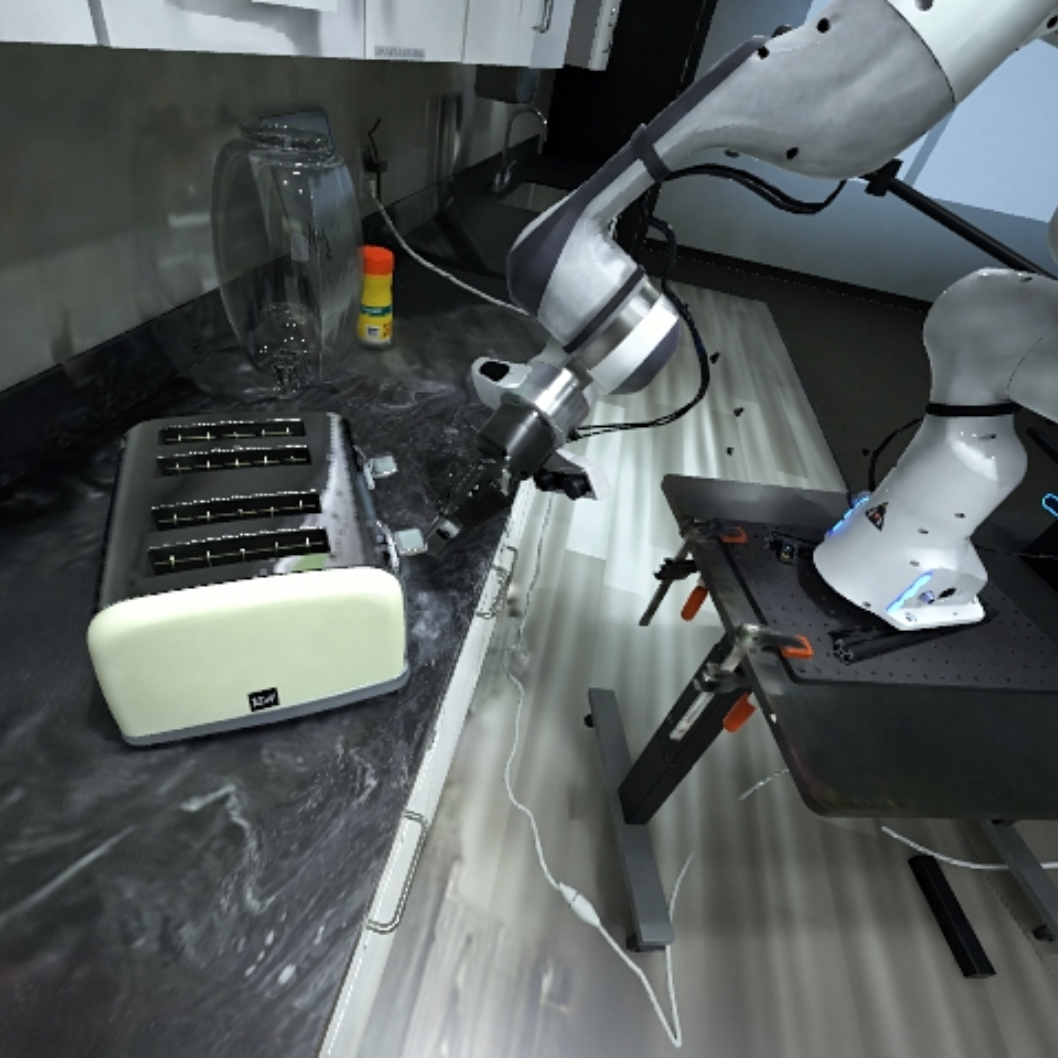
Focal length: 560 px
Prompt: Confirm or deny: the clear container is wider than 50 centimetres.
a. No
b. Yes
Response: a

Prompt: Work out how far the clear container is from the camera's viewpoint.
a. 120 centimetres
b. 77 centimetres
c. 187 centimetres
Response: b

Prompt: The cabinet door at column 508, row 34 vs the toaster at column 197, row 521, which is nearer the lens?
a. the toaster
b. the cabinet door
Response: a

